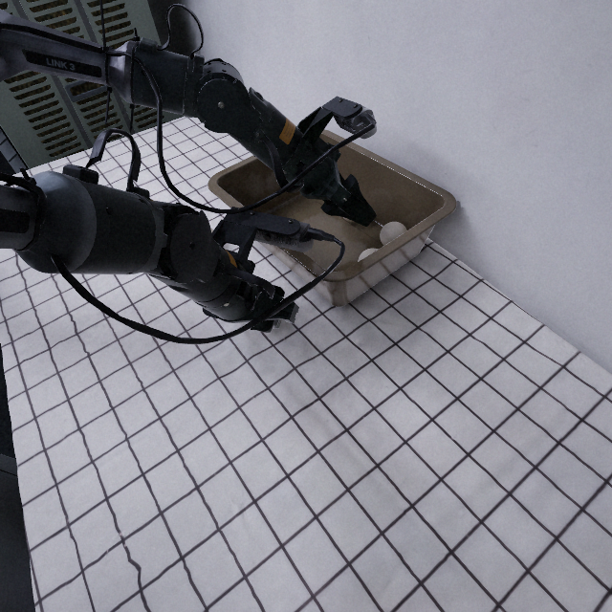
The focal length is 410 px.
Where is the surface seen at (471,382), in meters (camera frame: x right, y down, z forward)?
(0.188, 0.087, 0.469)

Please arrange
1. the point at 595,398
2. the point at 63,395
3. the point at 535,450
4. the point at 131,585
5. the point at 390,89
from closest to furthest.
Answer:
the point at 131,585 → the point at 535,450 → the point at 595,398 → the point at 63,395 → the point at 390,89

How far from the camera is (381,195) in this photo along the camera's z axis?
2.081 ft

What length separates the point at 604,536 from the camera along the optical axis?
36.4 cm

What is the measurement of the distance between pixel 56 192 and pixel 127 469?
326 mm

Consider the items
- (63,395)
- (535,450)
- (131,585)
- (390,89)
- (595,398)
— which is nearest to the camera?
(131,585)

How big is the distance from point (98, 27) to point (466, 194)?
36.47 inches

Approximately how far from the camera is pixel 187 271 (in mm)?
312

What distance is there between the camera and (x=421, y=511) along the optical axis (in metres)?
0.389

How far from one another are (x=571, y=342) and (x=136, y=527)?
51.7 centimetres

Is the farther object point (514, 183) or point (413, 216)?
point (413, 216)

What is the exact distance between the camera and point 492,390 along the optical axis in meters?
0.461

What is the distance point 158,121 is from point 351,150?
33.6 centimetres

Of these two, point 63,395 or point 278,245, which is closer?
point 278,245

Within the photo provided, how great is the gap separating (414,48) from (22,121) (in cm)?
90.1

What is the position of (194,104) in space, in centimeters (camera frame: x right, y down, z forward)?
(-11.7, -21.2, 43.6)

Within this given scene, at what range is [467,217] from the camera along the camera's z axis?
0.548 metres

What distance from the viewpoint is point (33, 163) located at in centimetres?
100.3

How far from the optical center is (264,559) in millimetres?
375

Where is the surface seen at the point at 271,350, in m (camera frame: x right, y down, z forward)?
(-0.044, 0.056, 0.520)

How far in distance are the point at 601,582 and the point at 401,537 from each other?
16.3 centimetres

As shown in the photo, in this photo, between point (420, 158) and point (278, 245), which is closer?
point (278, 245)

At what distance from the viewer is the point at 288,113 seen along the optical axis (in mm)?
850
